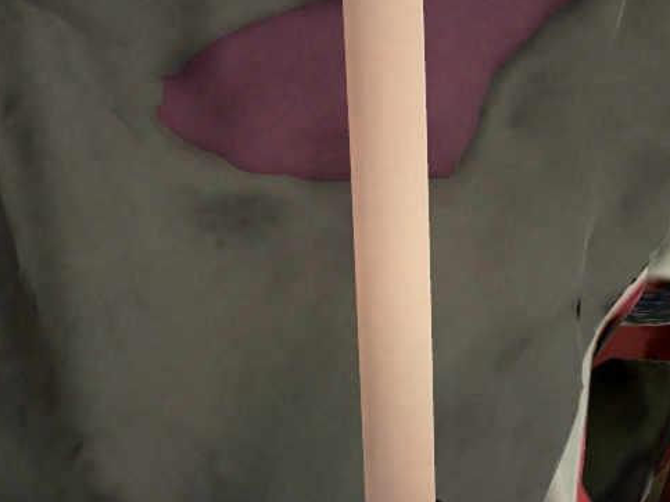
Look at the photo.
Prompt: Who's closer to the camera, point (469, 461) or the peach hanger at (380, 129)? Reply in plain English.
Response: From the camera's viewpoint, the closer of point (469, 461) and the peach hanger at (380, 129) is the peach hanger at (380, 129).

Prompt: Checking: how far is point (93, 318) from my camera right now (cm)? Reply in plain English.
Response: Point (93, 318) is at a depth of 21.3 centimeters.

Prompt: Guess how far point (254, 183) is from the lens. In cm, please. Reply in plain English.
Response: Point (254, 183) lies at roughly 24.0 centimeters from the camera.

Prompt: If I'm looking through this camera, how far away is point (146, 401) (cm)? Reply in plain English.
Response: Relative to the camera, point (146, 401) sits at a depth of 22.5 centimeters.

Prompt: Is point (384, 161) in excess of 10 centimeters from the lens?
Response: Nope

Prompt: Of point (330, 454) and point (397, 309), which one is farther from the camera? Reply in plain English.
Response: Of point (397, 309) and point (330, 454), the one sitting further away is point (330, 454).

